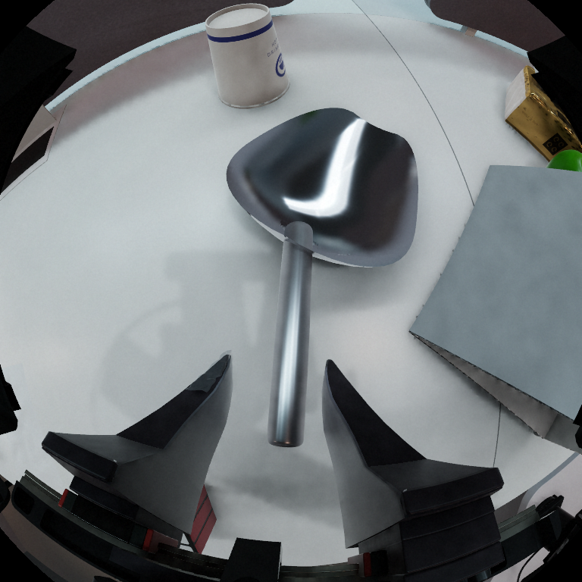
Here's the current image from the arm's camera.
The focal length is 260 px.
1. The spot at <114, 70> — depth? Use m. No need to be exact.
0.23 m.
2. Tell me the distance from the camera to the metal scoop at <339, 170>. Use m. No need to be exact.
It's about 0.19 m away.
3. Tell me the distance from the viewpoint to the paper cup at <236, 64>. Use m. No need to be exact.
0.15 m or so.
